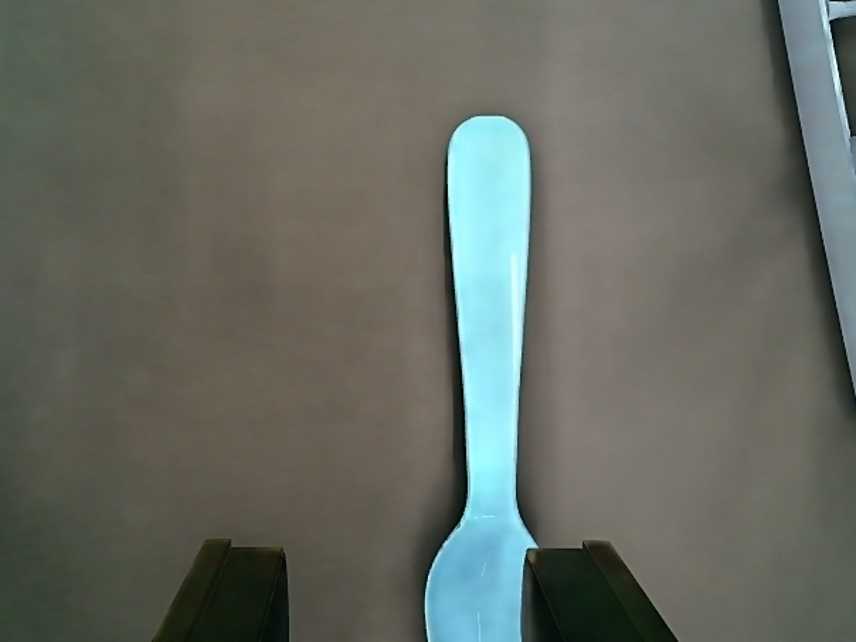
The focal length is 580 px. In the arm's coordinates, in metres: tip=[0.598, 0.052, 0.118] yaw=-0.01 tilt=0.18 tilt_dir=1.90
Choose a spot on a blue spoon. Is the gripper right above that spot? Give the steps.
Blue spoon: at (492, 576)
Going straight down, the gripper lands at: (406, 498)
Gap right in the picture ≈ 0.023 m
Gap up in the picture ≈ -0.019 m
Picture right, in the arm's axes = (cos(yaw), sin(yaw)) = (cos(-0.01), sin(-0.01)) = (1.000, -0.010)
Picture up, in the arm's axes = (-sin(yaw), cos(yaw)) = (0.010, 1.000)
Move = gap right * picture right + gap up * picture up = 0.023 * (1.000, -0.010) + (-0.019) * (0.010, 1.000) = (0.023, -0.019) m
New position = tip + move = (0.598, 0.052) + (0.023, -0.019) = (0.621, 0.033) m
Distance to move = sqrt(0.023^2 + (-0.019)^2) = 0.030 m
Lined up (within 0.02 m)? 0.030 >= 0.02, so no
